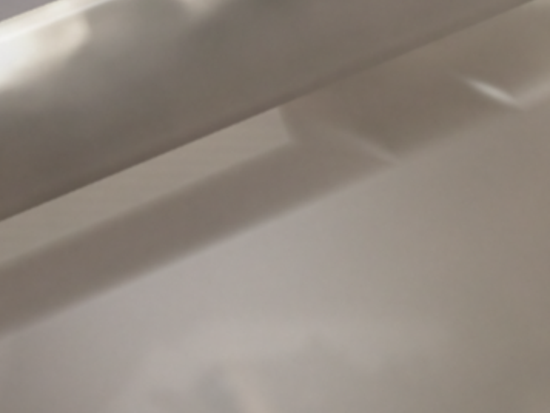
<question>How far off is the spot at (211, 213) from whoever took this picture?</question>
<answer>approximately 24.3 cm</answer>
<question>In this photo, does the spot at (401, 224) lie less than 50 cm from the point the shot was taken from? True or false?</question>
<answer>true</answer>
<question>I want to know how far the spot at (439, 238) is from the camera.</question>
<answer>approximately 24.3 cm</answer>
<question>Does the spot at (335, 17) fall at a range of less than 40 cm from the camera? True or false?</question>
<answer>true</answer>
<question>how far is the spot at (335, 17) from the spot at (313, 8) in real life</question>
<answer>approximately 0.4 cm</answer>
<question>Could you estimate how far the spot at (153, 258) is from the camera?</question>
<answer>approximately 23.8 cm</answer>
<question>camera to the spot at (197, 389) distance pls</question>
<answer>approximately 22.6 cm</answer>
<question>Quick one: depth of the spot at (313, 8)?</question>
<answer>approximately 25.8 cm</answer>
